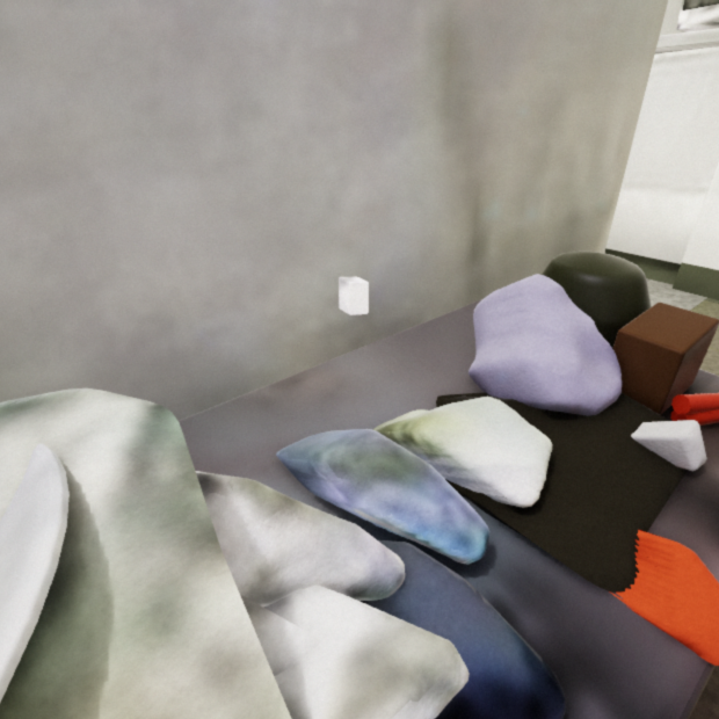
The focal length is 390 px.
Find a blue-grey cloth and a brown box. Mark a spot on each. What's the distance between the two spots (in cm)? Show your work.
Blue-grey cloth: at (347, 462), depth ≈ 25.3 cm
Brown box: at (675, 356), depth ≈ 33.2 cm
Offset across the image ≈ 27.5 cm
Depth offset = 33.2 − 25.3 = 7.9 cm
Straight-line distance = √(offset across the image² + depth offset²) = √(27.5² + 7.9²) = 28.6 cm
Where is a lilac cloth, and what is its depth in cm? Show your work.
Pixel: (567, 348)
Opposite edges: (474, 332), (614, 352)
Span in pixels = √((614 − 474)² + (352 − 332)²) = 141 px
Actual span ≈ 13.7 cm
Depth = focal length × actual span / span in pixels = 390 × 13.7 / 141 = 37.9 cm
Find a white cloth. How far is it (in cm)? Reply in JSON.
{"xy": [488, 437], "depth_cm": 28.6}
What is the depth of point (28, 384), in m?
0.328
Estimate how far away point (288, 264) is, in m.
0.426
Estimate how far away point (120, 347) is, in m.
0.359
